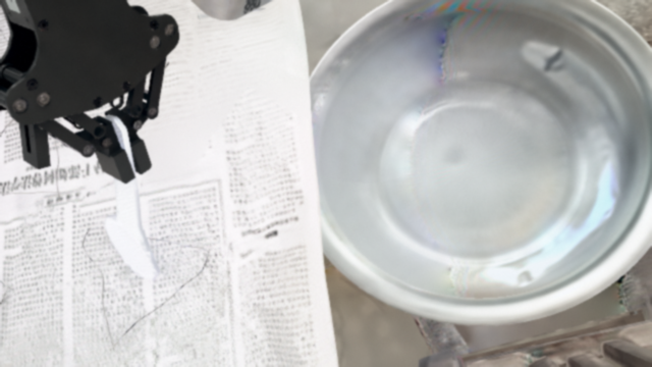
From the camera, how far is the white utensil at (129, 244)?
about 37.6 cm

Tell me which of the surface at (182, 262) and the surface at (387, 98) is more distant from the lens.
the surface at (387, 98)

Depth to the surface at (175, 51), please.
about 44.7 cm

